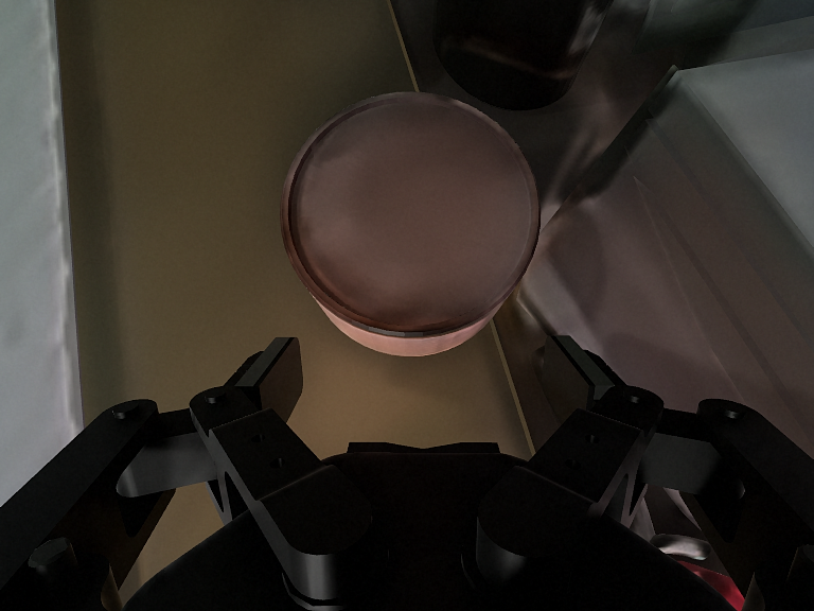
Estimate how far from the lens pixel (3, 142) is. approx. 19.6 cm
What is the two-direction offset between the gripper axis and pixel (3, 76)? left by 20.7 cm, up by 10.7 cm
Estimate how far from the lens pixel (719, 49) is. approx. 19.1 cm
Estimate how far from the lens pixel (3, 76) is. approx. 20.5 cm
